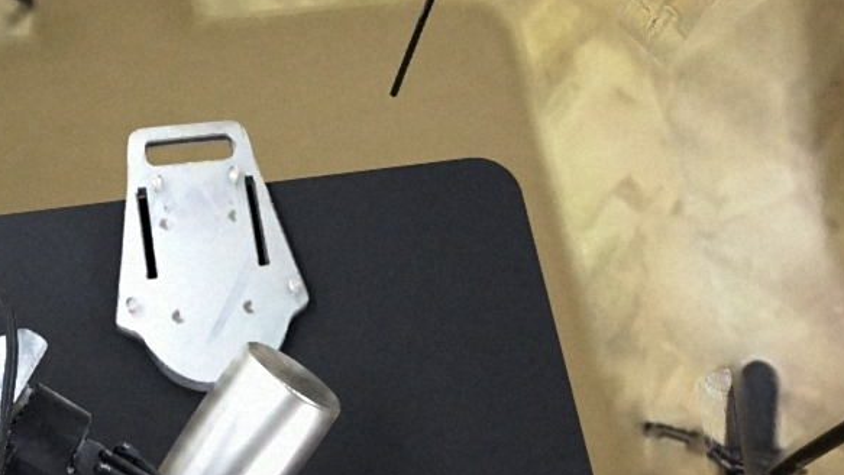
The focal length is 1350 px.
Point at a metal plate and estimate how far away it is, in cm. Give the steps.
Position in the image: (209, 274)
Opposite edges: (118, 281), (279, 219)
Apparent size = √((279 - 118)² + (281 - 219)²) = 173 px
Real size ≈ 17.1 cm
Distance from the camera = focal length × real size / apparent size = 1350 × 17.1 / 173 = 133.4 cm
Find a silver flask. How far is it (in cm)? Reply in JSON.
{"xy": [249, 471], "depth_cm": 101.9}
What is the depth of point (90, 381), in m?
1.296
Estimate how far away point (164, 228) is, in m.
1.335
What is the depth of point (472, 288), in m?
1.374
